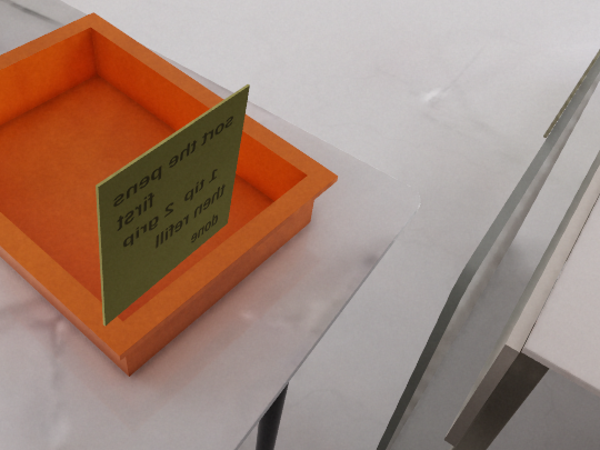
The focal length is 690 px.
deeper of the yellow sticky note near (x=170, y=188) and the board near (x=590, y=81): The board.
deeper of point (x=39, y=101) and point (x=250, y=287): Point (x=39, y=101).
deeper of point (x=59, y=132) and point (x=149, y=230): Point (x=59, y=132).
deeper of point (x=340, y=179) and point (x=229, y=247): Point (x=340, y=179).
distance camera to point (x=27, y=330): 62.9 cm.
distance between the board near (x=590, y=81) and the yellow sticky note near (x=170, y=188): 98.9 cm.
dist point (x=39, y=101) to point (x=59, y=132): 5.6 cm.
